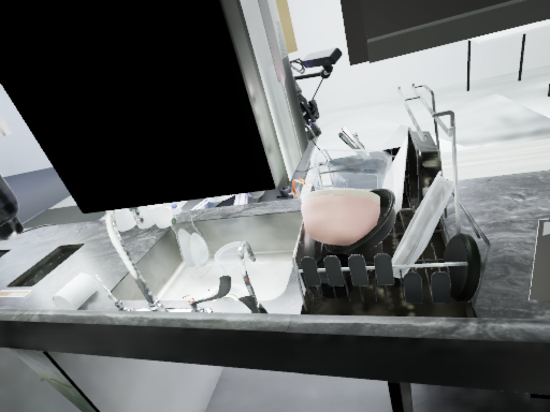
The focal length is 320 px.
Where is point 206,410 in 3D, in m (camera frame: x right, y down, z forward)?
(-0.283, 0.848, 1.344)

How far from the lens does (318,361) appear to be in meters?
0.517

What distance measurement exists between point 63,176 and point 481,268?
2.030ft

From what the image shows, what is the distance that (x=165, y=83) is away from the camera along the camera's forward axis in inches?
13.94

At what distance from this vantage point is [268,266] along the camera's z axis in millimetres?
1065

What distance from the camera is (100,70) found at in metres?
0.366

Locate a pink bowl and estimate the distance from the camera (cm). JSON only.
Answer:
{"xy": [326, 210], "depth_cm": 56.9}

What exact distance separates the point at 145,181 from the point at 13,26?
22.0 cm

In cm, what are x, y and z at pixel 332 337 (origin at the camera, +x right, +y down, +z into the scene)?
(8.5, 19.4, 48.0)

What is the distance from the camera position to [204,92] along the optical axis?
0.348m

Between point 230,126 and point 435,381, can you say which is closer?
point 230,126

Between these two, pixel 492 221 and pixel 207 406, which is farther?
pixel 207 406

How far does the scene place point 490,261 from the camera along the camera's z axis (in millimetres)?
650

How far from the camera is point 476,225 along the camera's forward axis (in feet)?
1.634

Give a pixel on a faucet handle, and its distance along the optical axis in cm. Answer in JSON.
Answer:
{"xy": [226, 282], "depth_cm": 66.3}

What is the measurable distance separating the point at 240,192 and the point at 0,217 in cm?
59.0

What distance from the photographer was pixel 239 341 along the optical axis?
1.794 feet

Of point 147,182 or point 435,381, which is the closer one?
point 147,182

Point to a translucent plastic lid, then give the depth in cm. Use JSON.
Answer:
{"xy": [423, 227], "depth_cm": 47.1}

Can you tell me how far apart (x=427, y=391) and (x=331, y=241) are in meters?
0.940
